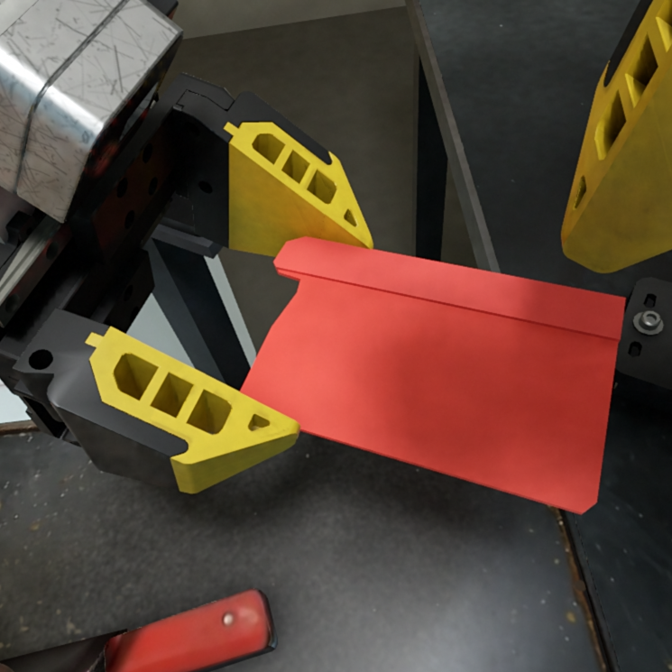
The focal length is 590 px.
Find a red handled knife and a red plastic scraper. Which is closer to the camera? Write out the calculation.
Red handled knife: pixel (186, 653), depth ≈ 26.8 cm
Red plastic scraper: pixel (439, 401), depth ≈ 17.9 cm
Depths: 17.9 < 26.8
Answer: red plastic scraper
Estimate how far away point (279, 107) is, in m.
2.001
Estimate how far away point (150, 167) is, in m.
0.194
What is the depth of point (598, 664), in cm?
26.1
